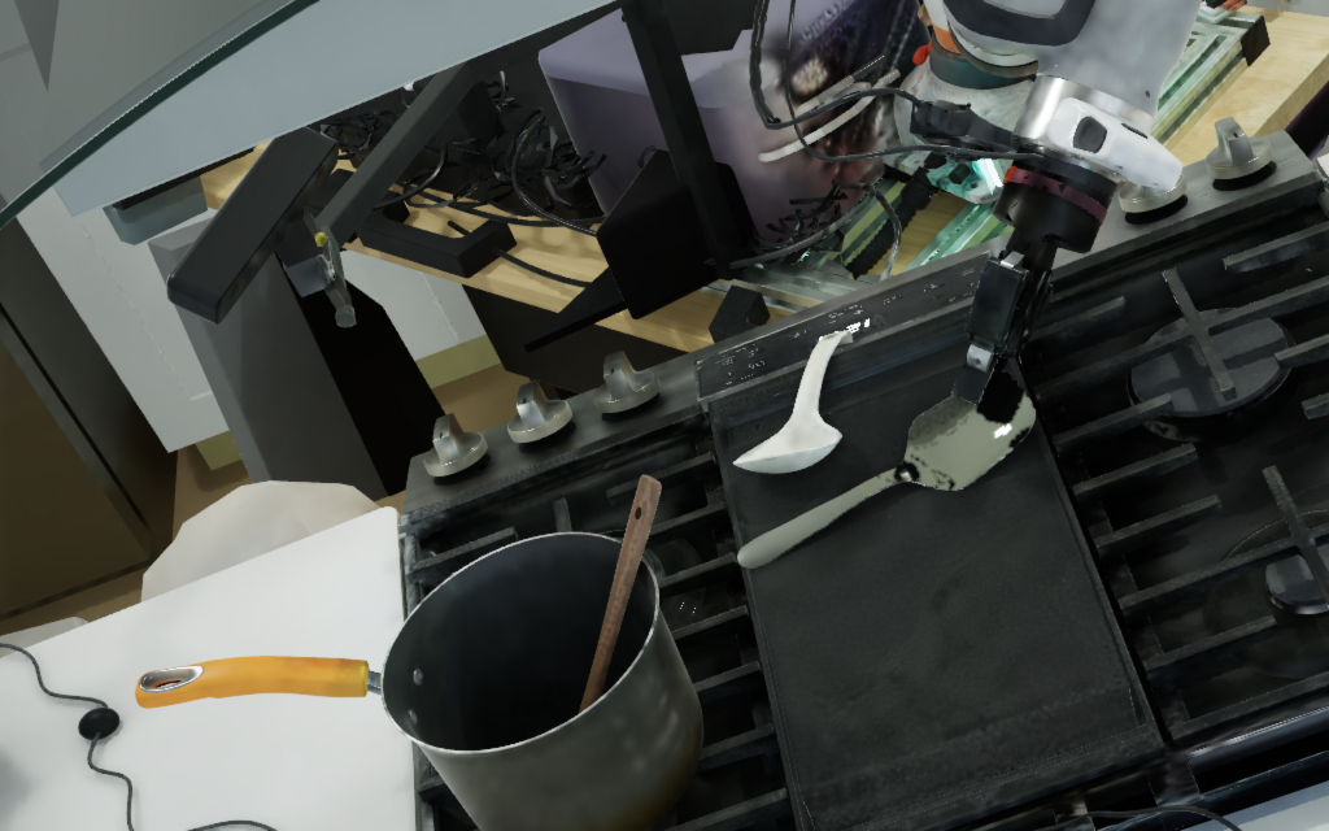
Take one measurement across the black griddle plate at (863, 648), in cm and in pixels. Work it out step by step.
Real size ≈ 23.2 cm
Opposite edges: (772, 710), (1101, 583)
Apparent size = sqrt((1101 - 772)^2 + (710 - 583)^2) = 353 px
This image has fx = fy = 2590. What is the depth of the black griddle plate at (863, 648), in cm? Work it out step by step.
Depth = focal length * real size / apparent size = 2590 * 23.2 / 353 = 170.2 cm
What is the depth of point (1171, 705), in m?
1.616
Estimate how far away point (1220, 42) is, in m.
2.463
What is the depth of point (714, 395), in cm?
203.4
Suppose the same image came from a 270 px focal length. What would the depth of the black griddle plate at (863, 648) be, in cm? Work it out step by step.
Depth = focal length * real size / apparent size = 270 * 23.2 / 353 = 17.7 cm
